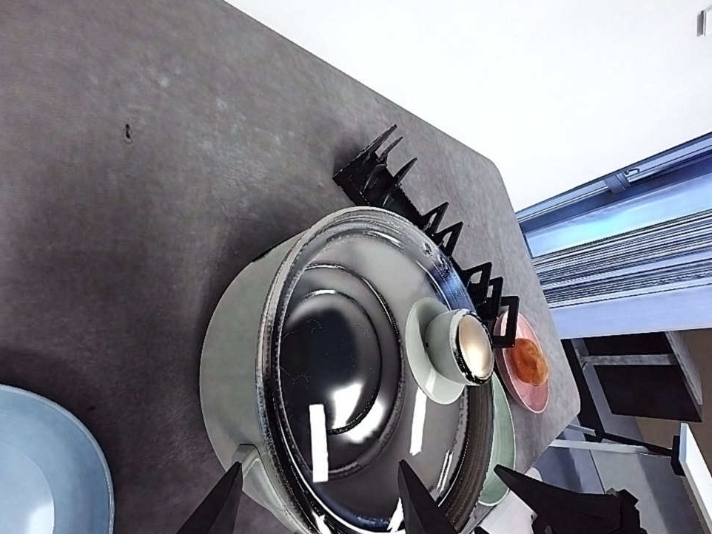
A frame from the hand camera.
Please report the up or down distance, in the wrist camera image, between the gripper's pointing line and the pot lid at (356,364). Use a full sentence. On the wrist cam picture, the pot lid is away from where the fingers aim, vertically, by 10 millimetres up.
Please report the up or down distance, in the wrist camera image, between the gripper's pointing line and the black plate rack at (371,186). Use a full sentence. On the wrist cam picture, the black plate rack is away from where the fingers aim, vertically, by 117 millimetres up.
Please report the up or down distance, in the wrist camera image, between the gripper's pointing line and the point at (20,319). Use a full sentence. On the wrist cam picture, the point at (20,319) is away from where the fingers aim, vertically, by 20 millimetres up.
